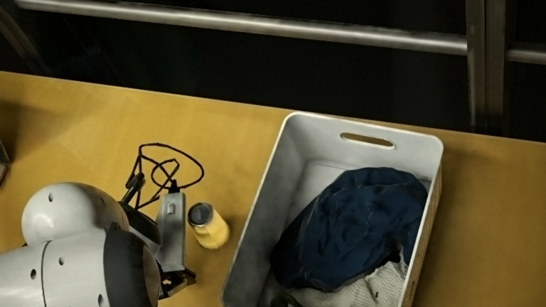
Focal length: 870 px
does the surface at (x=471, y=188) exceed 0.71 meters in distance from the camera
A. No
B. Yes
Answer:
B. Yes
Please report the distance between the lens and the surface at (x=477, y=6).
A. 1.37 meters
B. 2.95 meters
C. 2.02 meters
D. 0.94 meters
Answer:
A. 1.37 meters
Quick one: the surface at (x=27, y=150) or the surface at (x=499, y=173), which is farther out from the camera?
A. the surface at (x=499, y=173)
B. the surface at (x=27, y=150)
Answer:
B. the surface at (x=27, y=150)
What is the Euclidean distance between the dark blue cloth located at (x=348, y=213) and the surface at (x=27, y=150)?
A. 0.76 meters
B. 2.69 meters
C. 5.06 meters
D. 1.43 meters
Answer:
A. 0.76 meters
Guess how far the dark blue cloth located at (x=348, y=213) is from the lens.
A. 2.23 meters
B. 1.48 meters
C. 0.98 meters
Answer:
B. 1.48 meters
